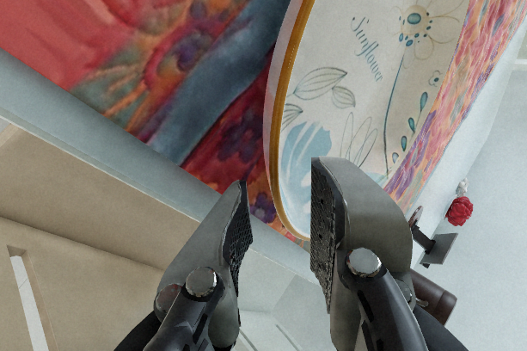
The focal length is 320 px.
the spot at column 371, row 58 ahead of fingertips along the gripper's axis - 4 in
jaw tip to the spot at column 181, row 191 distance - 2 in
the spot at column 371, row 58 horizontal side vs hand - Right
